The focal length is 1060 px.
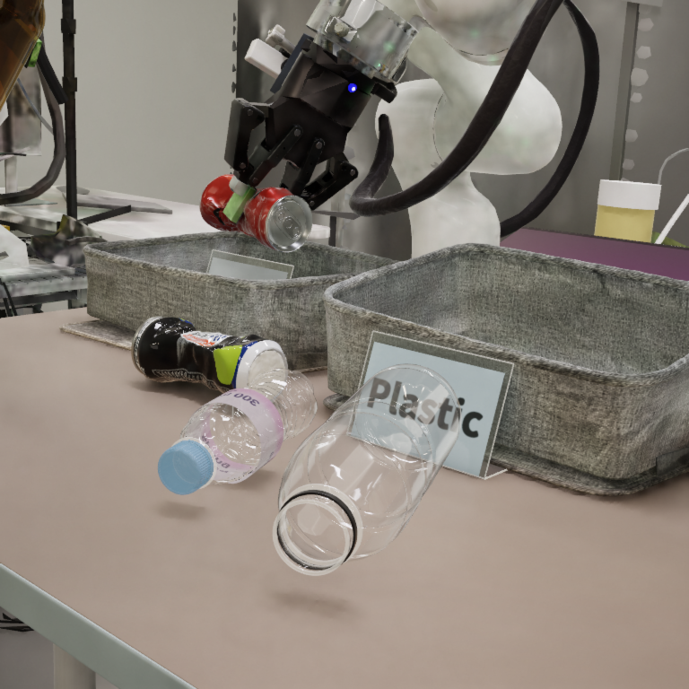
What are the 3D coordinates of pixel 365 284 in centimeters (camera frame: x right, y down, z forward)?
(1.7, -4.9, 86.7)

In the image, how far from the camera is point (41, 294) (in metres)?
2.16

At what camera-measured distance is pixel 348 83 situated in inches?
35.79

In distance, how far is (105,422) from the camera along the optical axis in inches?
30.94

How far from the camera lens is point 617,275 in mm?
877

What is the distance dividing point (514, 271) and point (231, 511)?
0.42m

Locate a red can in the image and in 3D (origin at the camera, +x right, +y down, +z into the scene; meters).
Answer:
[282, 227], at (-0.055, -0.103, 0.927)

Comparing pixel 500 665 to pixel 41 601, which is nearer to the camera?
pixel 500 665

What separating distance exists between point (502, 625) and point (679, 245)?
161.9 cm

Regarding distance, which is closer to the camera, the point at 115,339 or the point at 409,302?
the point at 409,302

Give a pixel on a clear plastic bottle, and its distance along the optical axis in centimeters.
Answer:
(380, 476), 53.9 centimeters

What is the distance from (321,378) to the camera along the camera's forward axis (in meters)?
0.94

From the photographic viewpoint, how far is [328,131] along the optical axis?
0.95 metres

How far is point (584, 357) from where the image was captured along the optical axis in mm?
918

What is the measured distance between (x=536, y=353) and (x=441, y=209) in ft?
1.25

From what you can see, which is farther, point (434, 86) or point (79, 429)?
point (434, 86)

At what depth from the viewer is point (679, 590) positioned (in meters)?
0.55

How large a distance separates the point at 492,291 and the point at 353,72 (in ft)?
0.76

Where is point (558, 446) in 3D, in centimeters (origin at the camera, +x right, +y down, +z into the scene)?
(14.3, 6.8, 70.3)

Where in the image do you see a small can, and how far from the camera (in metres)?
(152, 343), 0.864 metres
